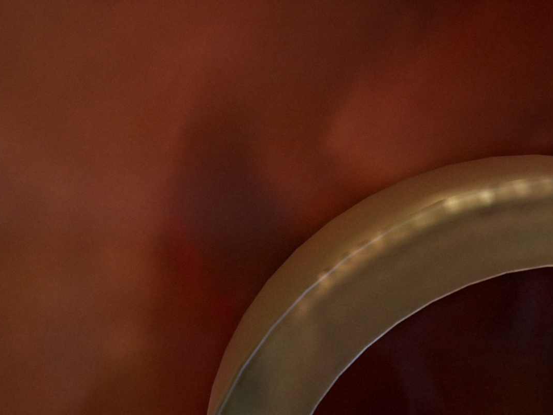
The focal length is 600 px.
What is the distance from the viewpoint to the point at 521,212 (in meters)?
0.06

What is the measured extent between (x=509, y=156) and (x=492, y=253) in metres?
0.02

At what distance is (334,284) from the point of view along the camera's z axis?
0.211 ft

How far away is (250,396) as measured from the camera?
0.07m

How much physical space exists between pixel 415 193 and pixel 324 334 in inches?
0.77

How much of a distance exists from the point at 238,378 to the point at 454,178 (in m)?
0.03

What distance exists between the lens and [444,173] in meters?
0.07

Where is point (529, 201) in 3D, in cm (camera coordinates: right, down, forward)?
(2.7, -0.1, 6.3)

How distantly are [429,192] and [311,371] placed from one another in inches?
0.95

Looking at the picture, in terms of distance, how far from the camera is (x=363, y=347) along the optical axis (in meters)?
0.07

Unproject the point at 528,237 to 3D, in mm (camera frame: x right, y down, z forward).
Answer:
(27, 3, 64)

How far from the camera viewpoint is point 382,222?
6.6cm

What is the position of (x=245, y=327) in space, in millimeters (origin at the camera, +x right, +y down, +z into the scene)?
(-4, 15, 76)

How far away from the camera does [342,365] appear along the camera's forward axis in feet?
0.22

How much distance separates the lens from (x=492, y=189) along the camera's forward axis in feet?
0.21

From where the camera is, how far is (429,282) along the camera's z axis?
0.06 metres
